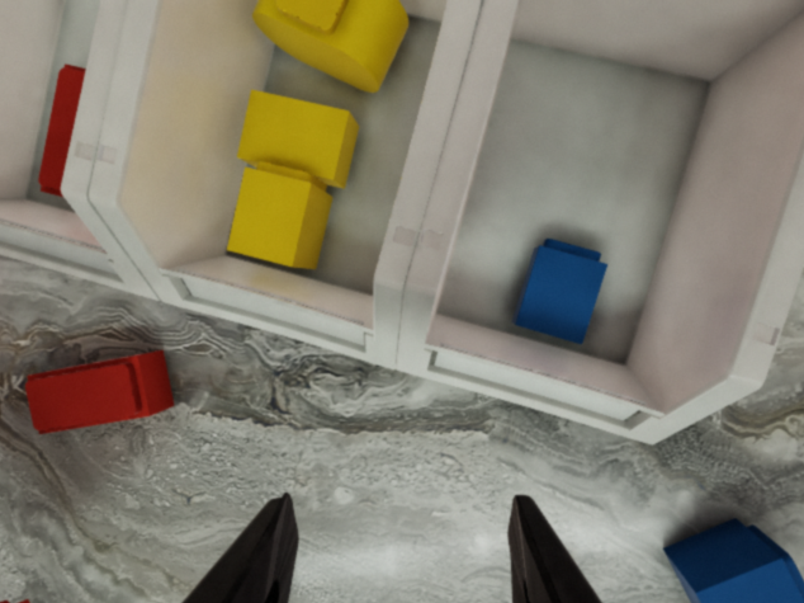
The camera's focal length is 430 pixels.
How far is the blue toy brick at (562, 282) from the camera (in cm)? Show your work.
Actual size: about 4.3 cm
Edge pixels: (547, 333), (574, 245)
Size in pixels = sqrt((574 - 547)^2 + (333 - 245)^2) = 92 px
Depth = focal length * actual size / size in pixels = 430 * 4.3 / 92 = 20.1 cm
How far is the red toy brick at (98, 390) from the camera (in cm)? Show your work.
Actual size: about 3.2 cm
Edge pixels: (93, 363), (104, 423)
Size in pixels = sqrt((104 - 93)^2 + (423 - 363)^2) = 61 px
Depth = focal length * actual size / size in pixels = 430 * 3.2 / 61 = 22.6 cm
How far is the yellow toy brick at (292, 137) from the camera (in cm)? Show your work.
Actual size: about 5.1 cm
Edge pixels: (243, 126), (353, 151)
Size in pixels = sqrt((353 - 243)^2 + (151 - 126)^2) = 113 px
Depth = focal length * actual size / size in pixels = 430 * 5.1 / 113 = 19.4 cm
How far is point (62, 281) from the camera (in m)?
0.25
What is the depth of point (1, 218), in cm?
19.6
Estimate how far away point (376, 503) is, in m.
0.23
